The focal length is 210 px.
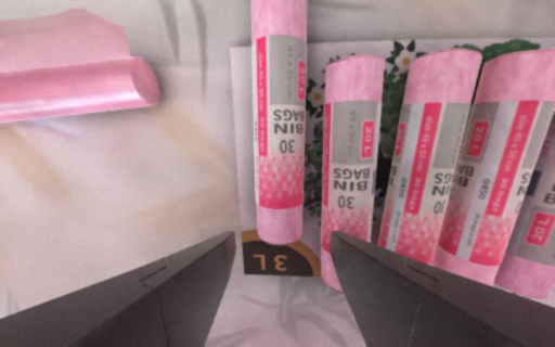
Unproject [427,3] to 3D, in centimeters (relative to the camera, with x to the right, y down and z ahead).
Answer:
(8.4, -9.5, 11.5)

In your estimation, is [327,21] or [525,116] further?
[327,21]

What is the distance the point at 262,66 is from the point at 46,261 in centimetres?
20.0

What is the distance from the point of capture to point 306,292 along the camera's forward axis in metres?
0.151

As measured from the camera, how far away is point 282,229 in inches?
4.26

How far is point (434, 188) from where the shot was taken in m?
0.098

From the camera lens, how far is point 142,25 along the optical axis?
0.117 metres

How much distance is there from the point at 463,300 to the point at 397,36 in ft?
0.443

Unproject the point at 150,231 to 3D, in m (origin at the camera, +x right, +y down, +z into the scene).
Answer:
(-0.087, 0.040, 0.142)

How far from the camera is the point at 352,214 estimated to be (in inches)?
4.08

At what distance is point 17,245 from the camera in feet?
0.473

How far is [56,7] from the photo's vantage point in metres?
0.116

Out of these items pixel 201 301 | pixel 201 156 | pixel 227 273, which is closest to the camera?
pixel 201 301

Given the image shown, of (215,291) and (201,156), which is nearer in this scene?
(215,291)

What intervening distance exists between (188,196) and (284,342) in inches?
5.26

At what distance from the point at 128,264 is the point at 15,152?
100mm

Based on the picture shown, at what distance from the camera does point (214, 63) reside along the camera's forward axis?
0.121m
